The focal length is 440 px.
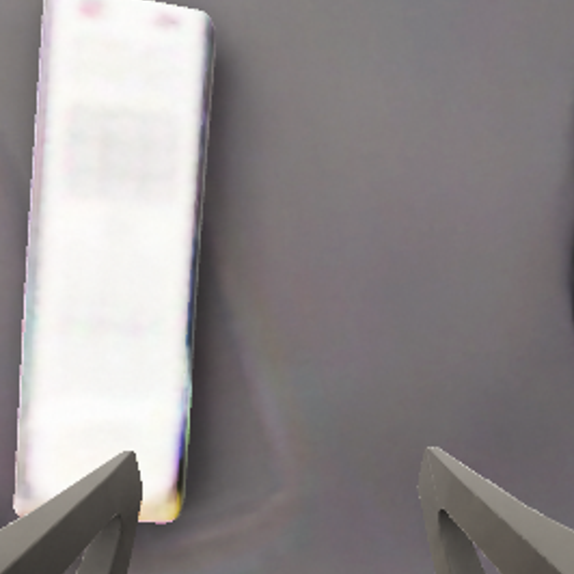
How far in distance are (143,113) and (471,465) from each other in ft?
0.59

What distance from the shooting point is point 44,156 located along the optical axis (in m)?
0.15

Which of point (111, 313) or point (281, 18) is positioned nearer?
point (111, 313)

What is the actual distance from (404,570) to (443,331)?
0.334 feet

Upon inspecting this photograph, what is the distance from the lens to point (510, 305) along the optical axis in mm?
184

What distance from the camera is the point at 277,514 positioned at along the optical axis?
16.2 centimetres

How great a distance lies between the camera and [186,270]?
153 mm

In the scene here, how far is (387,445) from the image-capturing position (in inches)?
6.72

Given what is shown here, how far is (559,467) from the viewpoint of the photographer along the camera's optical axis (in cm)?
17.8

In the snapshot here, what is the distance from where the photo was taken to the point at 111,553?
86mm

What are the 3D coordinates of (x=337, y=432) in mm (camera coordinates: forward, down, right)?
(169, 63, 21)

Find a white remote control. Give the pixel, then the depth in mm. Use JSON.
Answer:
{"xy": [143, 190], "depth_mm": 155}

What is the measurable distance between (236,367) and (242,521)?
0.06 m

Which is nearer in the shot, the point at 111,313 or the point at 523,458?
the point at 111,313

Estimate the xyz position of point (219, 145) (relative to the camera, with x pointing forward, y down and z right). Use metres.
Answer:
(0.179, -0.046, -0.025)

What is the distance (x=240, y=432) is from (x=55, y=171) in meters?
0.11

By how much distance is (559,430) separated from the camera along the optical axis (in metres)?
0.18
